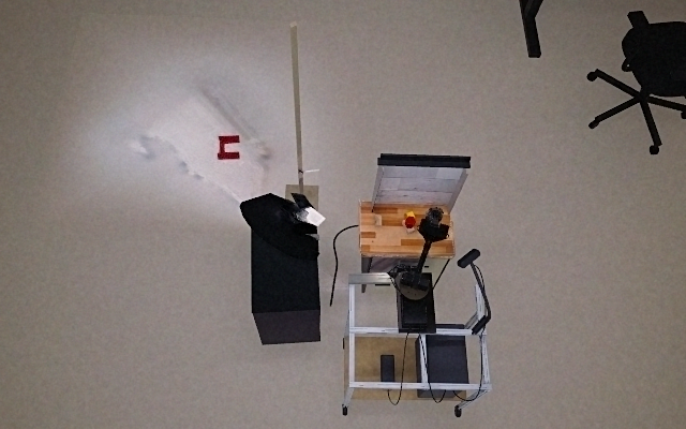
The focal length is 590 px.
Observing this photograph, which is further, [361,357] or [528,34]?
[528,34]

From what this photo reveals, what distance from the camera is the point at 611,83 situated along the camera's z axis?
3.527m

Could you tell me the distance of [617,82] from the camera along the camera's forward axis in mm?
3505

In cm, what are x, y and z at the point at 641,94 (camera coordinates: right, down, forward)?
(173.4, -69.4, 341.8)

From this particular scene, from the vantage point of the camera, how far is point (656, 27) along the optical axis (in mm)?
3215

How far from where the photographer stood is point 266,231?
98.46 inches

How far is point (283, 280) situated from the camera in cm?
243.1

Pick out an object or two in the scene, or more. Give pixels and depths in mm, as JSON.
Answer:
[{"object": "large black box", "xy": [280, 276], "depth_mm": 2438}]

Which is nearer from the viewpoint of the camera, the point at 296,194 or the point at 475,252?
the point at 475,252

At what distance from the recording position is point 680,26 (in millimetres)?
3227

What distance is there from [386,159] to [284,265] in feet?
2.054

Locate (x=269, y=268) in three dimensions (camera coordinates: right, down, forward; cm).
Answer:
(-30.6, 22.6, 245.1)

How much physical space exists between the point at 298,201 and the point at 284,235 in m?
0.187

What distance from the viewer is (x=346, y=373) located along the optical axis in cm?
261.2

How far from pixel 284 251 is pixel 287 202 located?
23.1cm

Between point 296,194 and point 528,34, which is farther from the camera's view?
point 528,34

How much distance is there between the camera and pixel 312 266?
2.464 m

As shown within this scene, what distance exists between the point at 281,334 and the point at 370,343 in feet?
1.335
